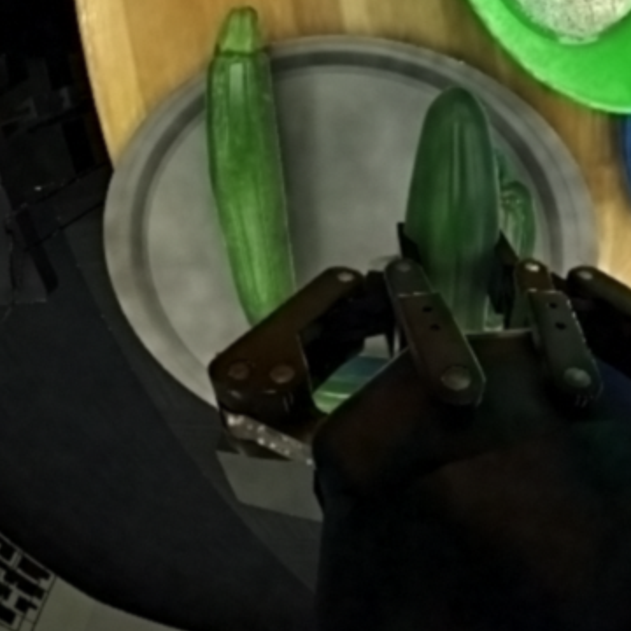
(1) The surface at (x=290, y=191) is it farther from camera than the surface at (x=225, y=177)? True or false?
Solution: true
(2) What's the camera's distance to the zucchini near (x=233, y=93), in metres? Just the number.
Solution: 0.174
(3) Please tell me the depth of the surface at (x=204, y=397) as seen from the camera. Give it in metres. Just the number.
Solution: 0.359
